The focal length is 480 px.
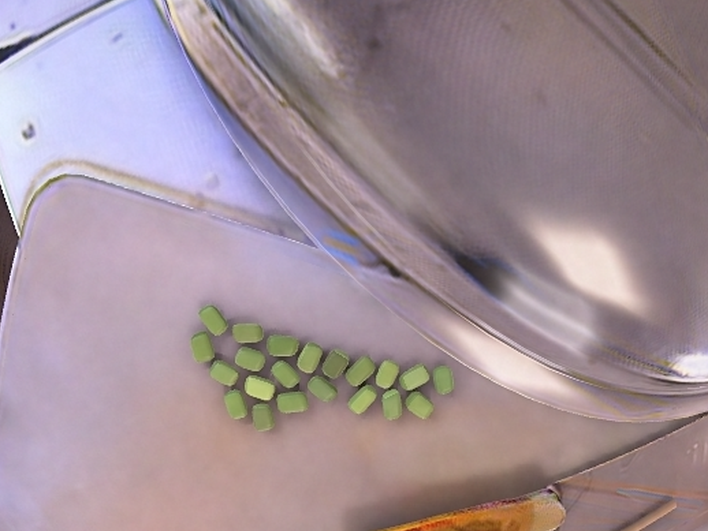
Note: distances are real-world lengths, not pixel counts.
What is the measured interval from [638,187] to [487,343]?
0.090 metres

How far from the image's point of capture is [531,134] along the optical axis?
151mm

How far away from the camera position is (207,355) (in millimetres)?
183

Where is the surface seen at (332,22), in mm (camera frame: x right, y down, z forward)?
(-5, -81, 148)

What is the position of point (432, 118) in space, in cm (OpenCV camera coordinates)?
(2.6, -4.8, 15.2)

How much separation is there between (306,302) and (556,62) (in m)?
0.130

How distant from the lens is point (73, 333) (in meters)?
0.178

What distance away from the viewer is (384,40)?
147 mm

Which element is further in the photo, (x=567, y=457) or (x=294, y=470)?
(x=567, y=457)

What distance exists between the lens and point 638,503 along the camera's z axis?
0.743ft

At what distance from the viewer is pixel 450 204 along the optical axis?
16.4 centimetres

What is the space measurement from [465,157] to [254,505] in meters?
0.168

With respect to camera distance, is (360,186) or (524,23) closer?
(524,23)

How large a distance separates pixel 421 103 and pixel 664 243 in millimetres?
108

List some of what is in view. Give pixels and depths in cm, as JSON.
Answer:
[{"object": "light wooden chopstick", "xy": [654, 515], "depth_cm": 22.4}]

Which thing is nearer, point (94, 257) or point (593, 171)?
point (593, 171)

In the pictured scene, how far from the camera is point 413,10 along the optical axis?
14.3cm

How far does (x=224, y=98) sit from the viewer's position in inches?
7.08
